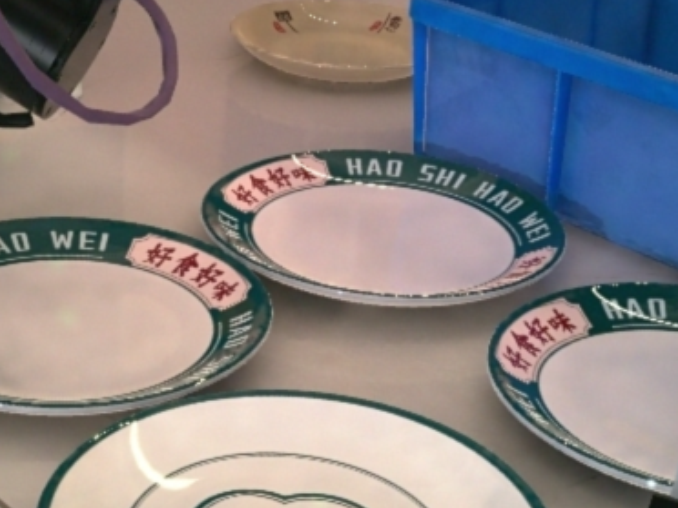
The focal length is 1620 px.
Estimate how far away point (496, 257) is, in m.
0.802
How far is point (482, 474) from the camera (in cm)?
60.4
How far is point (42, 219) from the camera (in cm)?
78.4
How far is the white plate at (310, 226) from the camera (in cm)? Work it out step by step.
Physical span ≈ 18.1 cm
Edge pixels: (200, 212), (566, 243)
Apparent span = √((566 - 200)² + (243 - 212)²) = 367 px
Depth = focal length · physical span / apparent span = 1620 · 18.1 / 367 = 79.9 cm
